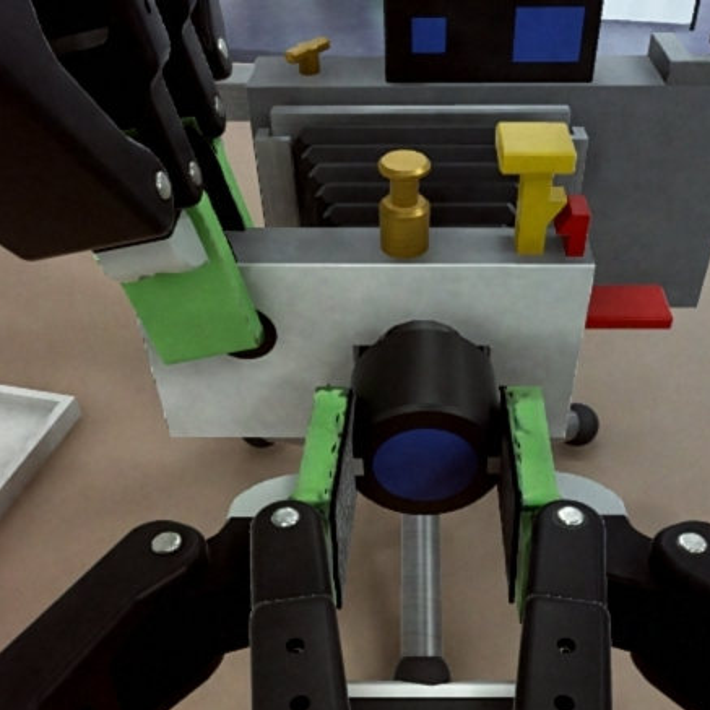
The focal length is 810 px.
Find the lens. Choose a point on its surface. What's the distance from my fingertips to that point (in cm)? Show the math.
Where the fingertips would meet: pixel (425, 431), depth ~ 17.6 cm
Lens: pixel (426, 442), depth ~ 16.4 cm
Ahead = object depth - fingertip depth = 16.4 - 17.6 = -1.2 cm
Right of the fingertips ~ 0.0 cm
Down from the fingertips ~ 0.2 cm
Distance = sqrt(ahead**2 + right**2 + down**2) = sqrt((-1.2)**2 + 0.0**2 + 0.2**2) = 1.2 cm
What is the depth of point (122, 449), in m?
0.385
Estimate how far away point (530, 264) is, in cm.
17.7
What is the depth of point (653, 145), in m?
0.236
